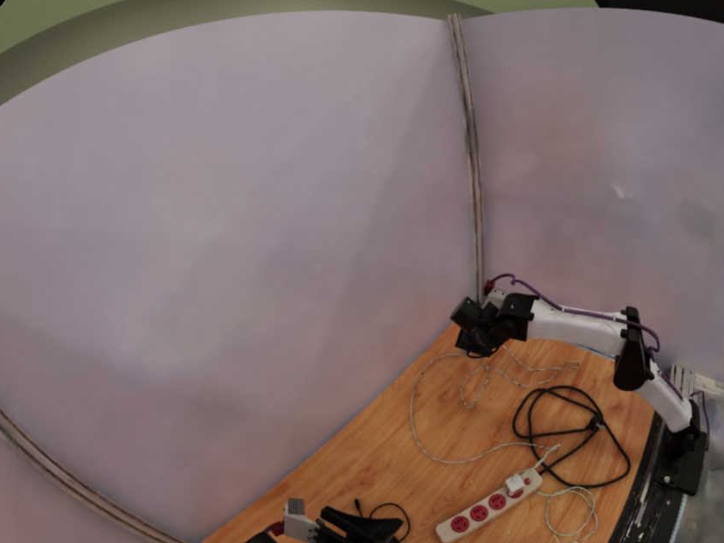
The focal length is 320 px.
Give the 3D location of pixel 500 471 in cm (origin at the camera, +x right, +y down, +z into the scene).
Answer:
(30.8, 44.6, 58.0)

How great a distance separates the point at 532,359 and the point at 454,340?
0.839 ft

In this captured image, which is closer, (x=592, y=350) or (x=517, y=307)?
(x=517, y=307)

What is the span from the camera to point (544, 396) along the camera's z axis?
0.71 m

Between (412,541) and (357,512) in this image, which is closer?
(412,541)

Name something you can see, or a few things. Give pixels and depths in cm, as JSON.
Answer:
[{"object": "white power strip", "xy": [475, 515], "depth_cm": 48.7}, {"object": "power strip cable", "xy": [551, 433], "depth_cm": 59.0}]

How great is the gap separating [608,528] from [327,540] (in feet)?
1.90

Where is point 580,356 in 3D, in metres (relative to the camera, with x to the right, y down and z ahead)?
(0.640, 0.245, 0.777)

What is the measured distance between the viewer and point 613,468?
1.566 ft

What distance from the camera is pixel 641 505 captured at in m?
0.37

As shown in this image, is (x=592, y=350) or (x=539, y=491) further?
(x=592, y=350)

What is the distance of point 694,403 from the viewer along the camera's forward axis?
0.38 m

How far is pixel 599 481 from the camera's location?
469 millimetres

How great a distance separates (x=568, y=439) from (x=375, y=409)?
1.676 ft

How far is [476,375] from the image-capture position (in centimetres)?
83.4

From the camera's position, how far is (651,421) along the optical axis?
532 mm

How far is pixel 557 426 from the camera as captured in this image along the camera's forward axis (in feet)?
2.06

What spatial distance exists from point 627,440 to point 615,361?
0.32 m
